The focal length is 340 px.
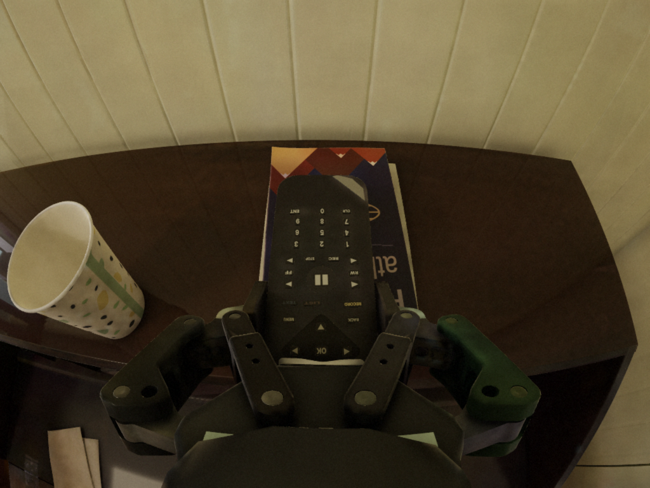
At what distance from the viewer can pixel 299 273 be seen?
6.83 inches

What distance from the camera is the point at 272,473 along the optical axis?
0.042 m

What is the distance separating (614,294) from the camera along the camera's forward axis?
27.9 centimetres

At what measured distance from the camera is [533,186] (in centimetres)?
35.3

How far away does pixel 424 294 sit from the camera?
0.286 meters

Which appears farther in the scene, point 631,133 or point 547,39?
point 631,133

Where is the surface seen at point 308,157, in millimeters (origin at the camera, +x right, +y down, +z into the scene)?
(-15, -78, 297)

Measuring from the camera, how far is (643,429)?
18.06 inches

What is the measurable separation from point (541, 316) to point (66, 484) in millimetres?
747

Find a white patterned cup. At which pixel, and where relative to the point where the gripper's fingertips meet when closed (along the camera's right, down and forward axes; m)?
(84, 284), offset (-0.158, -0.001, -0.003)

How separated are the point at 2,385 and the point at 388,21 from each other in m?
0.868

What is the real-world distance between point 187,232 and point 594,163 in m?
0.592

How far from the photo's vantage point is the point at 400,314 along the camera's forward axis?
137 mm

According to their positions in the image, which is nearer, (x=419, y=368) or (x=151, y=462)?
(x=419, y=368)

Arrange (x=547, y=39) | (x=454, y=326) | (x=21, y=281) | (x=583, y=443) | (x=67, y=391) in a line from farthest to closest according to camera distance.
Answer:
(x=67, y=391)
(x=583, y=443)
(x=547, y=39)
(x=21, y=281)
(x=454, y=326)

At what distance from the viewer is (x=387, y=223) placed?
0.259m

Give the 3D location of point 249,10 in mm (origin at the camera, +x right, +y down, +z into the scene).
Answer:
(-72, -223, 262)

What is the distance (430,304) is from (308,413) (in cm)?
21.7

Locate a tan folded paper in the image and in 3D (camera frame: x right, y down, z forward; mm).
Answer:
(70, 451), at (-442, 360, 386)
